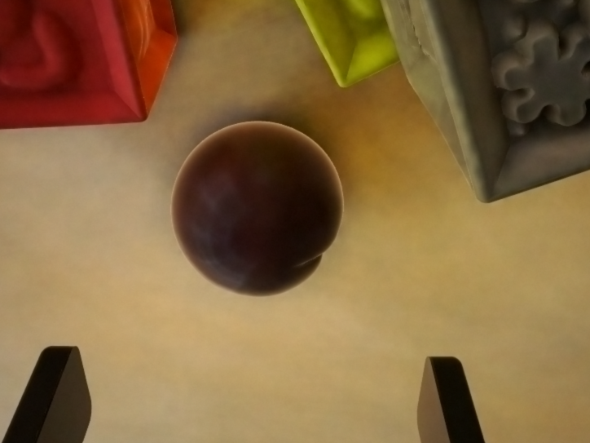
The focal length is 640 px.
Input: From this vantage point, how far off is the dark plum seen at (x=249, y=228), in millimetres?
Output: 174 mm
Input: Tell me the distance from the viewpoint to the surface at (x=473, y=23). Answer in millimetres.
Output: 87 mm
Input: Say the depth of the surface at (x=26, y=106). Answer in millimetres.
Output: 151 mm
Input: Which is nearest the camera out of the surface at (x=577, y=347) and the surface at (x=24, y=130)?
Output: the surface at (x=24, y=130)
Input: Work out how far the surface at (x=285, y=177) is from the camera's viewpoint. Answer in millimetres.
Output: 176 mm
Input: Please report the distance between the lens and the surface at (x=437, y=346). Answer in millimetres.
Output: 270 mm
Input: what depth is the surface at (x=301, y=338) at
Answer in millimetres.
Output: 267 mm
